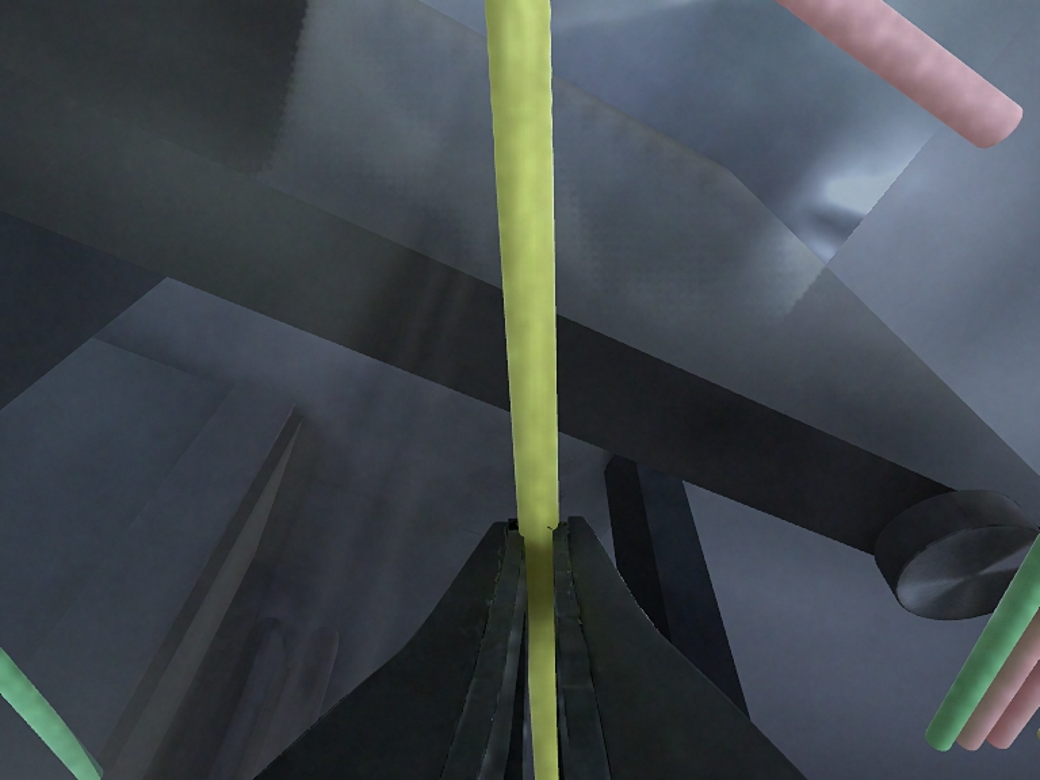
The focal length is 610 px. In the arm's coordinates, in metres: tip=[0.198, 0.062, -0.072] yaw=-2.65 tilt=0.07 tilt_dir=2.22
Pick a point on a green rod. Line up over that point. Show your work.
Green rod: pixel (1005, 629)
Spot straight below the gripper: (539, 455)
Offset right in the picture ≈ 0.102 m
Offset up in the picture ≈ -0.048 m
Picture right, in the arm's axes = (cos(yaw), sin(yaw)) = (cos(-2.65), sin(-2.65)) = (-0.882, -0.472)
Picture up, in the arm's axes = (-sin(yaw), cos(yaw)) = (0.472, -0.882)
Move = offset right * picture right + offset up * picture up = 0.102 * (-0.882, -0.472) + (-0.048) * (0.472, -0.882) = (-0.113, -0.006) m
Target = tip + move = (0.198, 0.062) + (-0.113, -0.006) = (0.085, 0.056) m
Length of the move = sqrt((-0.113)^2 + (-0.006)^2) = 0.113 m
Already lined up (within 0.02 m)? 0.113 >= 0.02, so no
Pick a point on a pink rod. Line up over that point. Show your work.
Pink rod: pixel (886, 45)
Spot straight below the gripper: (539, 455)
Offset right in the picture ≈ 0.042 m
Offset up in the picture ≈ 0.068 m
Picture right, in the arm's axes = (cos(yaw), sin(yaw)) = (cos(-2.65), sin(-2.65)) = (-0.882, -0.472)
Picture up, in the arm's axes = (-sin(yaw), cos(yaw)) = (0.472, -0.882)
Move = offset right * picture right + offset up * picture up = 0.042 * (-0.882, -0.472) + 0.068 * (0.472, -0.882) = (-0.005, -0.080) m
Target = tip + move = (0.198, 0.062) + (-0.005, -0.080) = (0.193, -0.018) m
Length of the move = sqrt((-0.005)^2 + (-0.080)^2) = 0.080 m
Already lined up (within 0.02 m)? 0.080 >= 0.02, so no
